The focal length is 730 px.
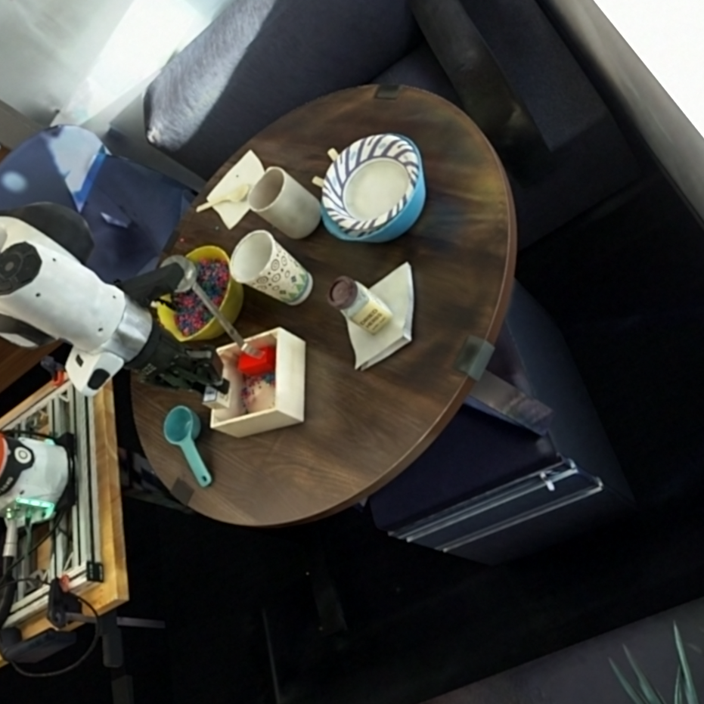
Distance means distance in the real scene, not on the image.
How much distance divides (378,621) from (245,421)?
1.203 m

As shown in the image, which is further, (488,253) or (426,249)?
(426,249)

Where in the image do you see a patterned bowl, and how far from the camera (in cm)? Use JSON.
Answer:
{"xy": [391, 165], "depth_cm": 109.7}

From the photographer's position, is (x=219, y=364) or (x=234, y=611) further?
(x=234, y=611)

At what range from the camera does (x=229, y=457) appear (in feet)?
3.750

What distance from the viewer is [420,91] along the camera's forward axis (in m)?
1.183

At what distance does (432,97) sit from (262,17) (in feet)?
3.984

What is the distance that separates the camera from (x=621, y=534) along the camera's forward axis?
5.782ft

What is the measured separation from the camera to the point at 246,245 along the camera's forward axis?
44.77 inches

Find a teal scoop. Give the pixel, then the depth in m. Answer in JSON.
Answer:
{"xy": [181, 420], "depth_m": 1.219}

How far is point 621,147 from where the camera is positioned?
1.918 metres

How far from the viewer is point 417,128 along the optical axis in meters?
1.156

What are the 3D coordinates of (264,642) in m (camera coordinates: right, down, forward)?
(-0.274, 0.905, 2.259)

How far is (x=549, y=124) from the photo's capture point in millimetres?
1894

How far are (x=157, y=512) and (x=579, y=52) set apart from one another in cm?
216.1

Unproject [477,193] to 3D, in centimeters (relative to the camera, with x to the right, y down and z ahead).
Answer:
(17.8, -22.5, 104.0)

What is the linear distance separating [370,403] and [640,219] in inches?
52.89

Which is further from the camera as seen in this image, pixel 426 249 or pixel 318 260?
pixel 318 260

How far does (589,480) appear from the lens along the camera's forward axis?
4.735ft
